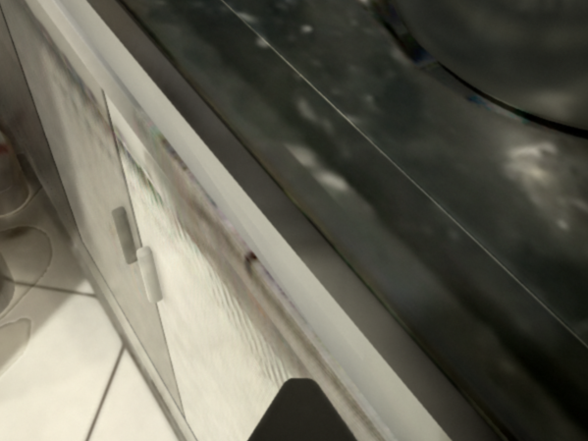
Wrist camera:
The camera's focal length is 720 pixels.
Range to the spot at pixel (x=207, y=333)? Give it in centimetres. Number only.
67.3

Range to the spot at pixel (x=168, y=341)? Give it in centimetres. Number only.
91.7

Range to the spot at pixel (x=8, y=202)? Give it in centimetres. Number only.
150.7

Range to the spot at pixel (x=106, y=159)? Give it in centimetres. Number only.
75.4

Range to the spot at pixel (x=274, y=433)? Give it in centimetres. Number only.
8.4

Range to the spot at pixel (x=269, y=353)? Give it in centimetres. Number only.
50.8

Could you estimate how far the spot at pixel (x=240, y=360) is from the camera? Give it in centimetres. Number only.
60.2

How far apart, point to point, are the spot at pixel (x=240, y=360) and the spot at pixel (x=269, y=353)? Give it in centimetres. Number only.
10.0

